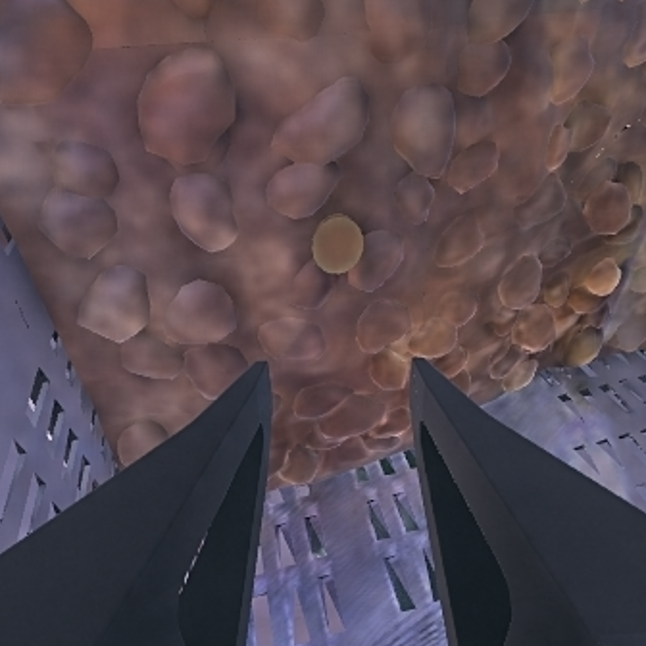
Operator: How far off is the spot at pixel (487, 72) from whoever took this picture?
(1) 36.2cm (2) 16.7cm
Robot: 2
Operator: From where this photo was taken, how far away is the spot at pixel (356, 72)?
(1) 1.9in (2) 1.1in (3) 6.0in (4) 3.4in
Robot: 3
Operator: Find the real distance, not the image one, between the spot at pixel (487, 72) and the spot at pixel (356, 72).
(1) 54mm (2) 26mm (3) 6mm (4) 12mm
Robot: 1
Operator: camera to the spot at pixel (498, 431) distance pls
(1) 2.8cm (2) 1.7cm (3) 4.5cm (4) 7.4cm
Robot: 4
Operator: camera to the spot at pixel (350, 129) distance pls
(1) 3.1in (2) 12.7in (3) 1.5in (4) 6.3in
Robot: 4
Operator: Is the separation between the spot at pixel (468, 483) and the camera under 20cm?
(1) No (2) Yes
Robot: 2
